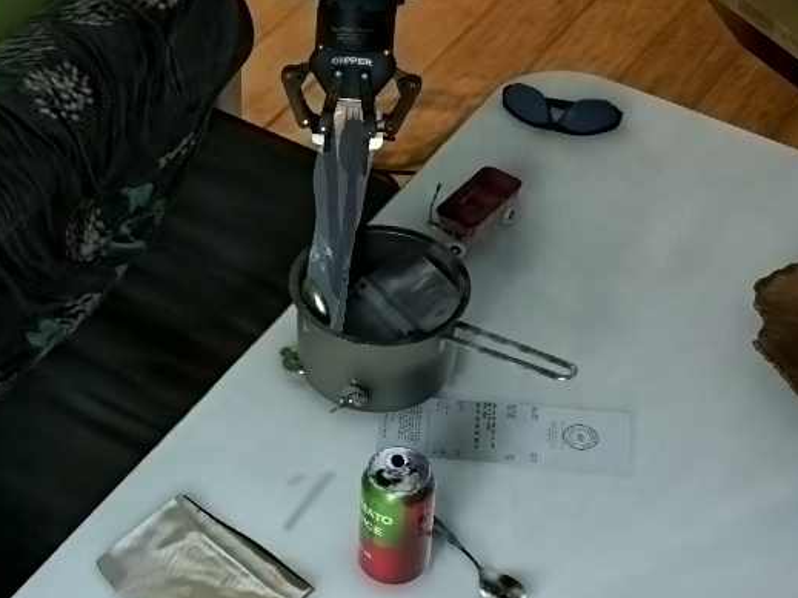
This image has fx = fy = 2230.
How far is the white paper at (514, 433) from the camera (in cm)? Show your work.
Real span ≈ 24.1 cm
Endpoints: (378, 423), (630, 443)
Span in pixels = √((630 - 378)² + (443 - 423)²) = 253 px
Depth = focal length · real span / span in pixels = 2230 · 24.1 / 253 = 212.4 cm
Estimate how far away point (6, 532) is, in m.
2.321
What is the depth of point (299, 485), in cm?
208.8
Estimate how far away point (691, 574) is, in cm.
201.9
